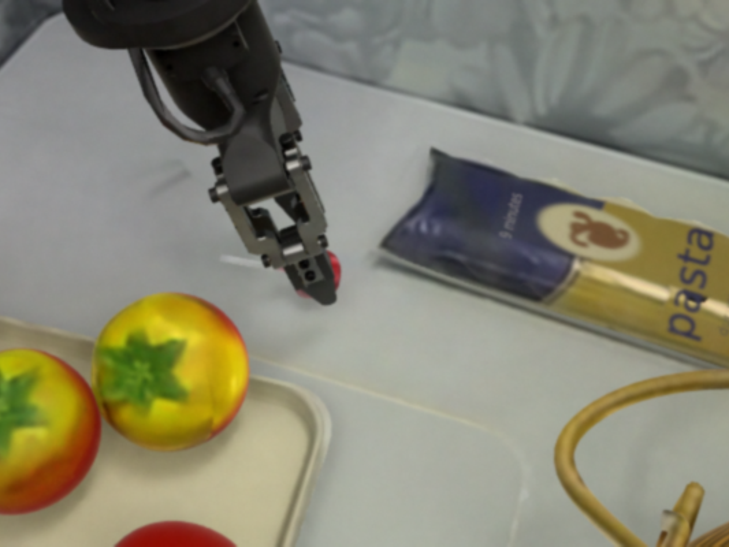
Operator: I'd like the distance from the camera to the point at (272, 253). [centimetres] Format: JSON
Robot: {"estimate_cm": 44.9}
Operator: distance the pasta packet at (486, 203) and the point at (554, 216)
[centimetres] Format: JSON
Robot: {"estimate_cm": 3.8}
Operator: Estimate the distance from the camera to the brown wicker basket at (613, 404). [centimetres] Format: JSON
Robot: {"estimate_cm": 38.9}
